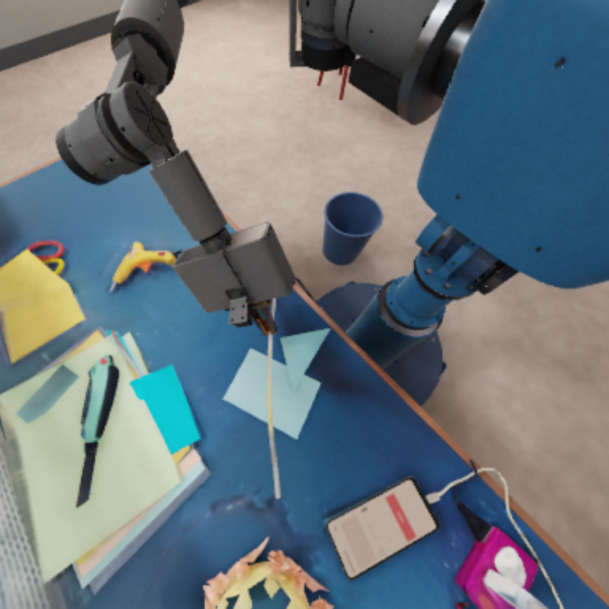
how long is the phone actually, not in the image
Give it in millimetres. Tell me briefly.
Roughly 161 millimetres.
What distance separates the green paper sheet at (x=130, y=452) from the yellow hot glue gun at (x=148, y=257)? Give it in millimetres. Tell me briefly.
Roughly 382 millimetres.
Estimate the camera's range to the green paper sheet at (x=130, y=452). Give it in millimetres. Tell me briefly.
Roughly 463 millimetres.
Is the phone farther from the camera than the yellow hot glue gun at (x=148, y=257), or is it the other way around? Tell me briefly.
Farther: the yellow hot glue gun
